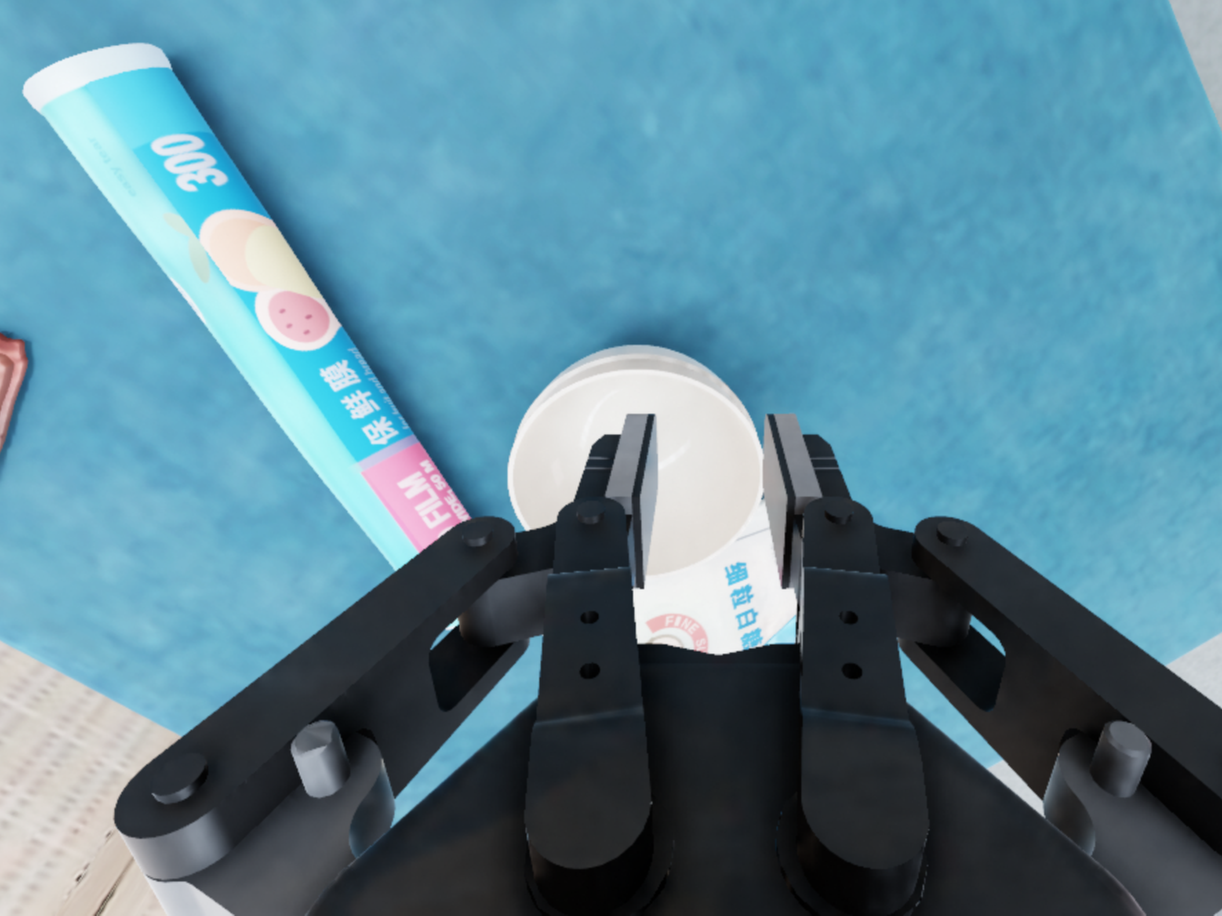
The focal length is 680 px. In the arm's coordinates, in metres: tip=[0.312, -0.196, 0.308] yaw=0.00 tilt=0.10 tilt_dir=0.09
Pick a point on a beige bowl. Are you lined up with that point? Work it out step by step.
Beige bowl: at (619, 355)
Going straight down, the gripper lands at: (666, 253)
Offset right in the image ≈ -0.024 m
Offset up in the image ≈ -0.031 m
Image right, in the arm's axes = (cos(yaw), sin(yaw)) = (cos(0.00), sin(0.00)) = (1.000, 0.000)
Image up, in the arm's axes = (-sin(yaw), cos(yaw)) = (0.000, 1.000)
Move = offset right · image right + offset up · image up = -0.024 · (1.000, 0.000) + (-0.031) · (0.000, 1.000) = (-0.024, -0.031) m
New position = tip + move = (0.312, -0.196) + (-0.024, -0.031) = (0.288, -0.227) m
Distance to move = √((-0.024)² + (-0.031)²) = 0.039 m
Lined up (within 0.02 m)? 0.039 ≥ 0.02, so no
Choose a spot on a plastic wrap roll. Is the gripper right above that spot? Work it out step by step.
Plastic wrap roll: at (222, 277)
Going straight down, the gripper lands at: (666, 253)
Offset right in the image ≈ -0.189 m
Offset up in the image ≈ 0.005 m, after correcting for the viewing angle (in raw pixels, the point is below the landing spot)
Image right, in the arm's axes = (cos(yaw), sin(yaw)) = (cos(0.00), sin(0.00)) = (1.000, 0.000)
Image up, in the arm's axes = (-sin(yaw), cos(yaw)) = (0.000, 1.000)
Move = offset right · image right + offset up · image up = -0.189 · (1.000, 0.000) + 0.005 · (0.000, 1.000) = (-0.189, 0.005) m
New position = tip + move = (0.312, -0.196) + (-0.189, 0.005) = (0.123, -0.191) m
Distance to move = √((-0.189)² + 0.005²) = 0.189 m
Lined up (within 0.02 m)? 0.189 ≥ 0.02, so no
